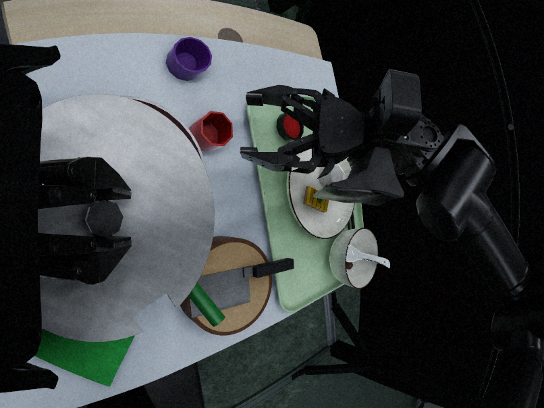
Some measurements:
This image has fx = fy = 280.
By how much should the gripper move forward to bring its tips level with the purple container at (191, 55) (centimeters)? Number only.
20.9
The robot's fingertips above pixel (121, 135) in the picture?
No
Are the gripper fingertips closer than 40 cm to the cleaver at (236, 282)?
Yes
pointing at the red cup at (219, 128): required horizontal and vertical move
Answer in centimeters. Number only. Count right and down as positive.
(2.5, -12.7)
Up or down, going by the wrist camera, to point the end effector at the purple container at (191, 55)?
up
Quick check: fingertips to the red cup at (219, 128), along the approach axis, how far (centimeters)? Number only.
23.5
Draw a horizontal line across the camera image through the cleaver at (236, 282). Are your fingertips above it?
Yes
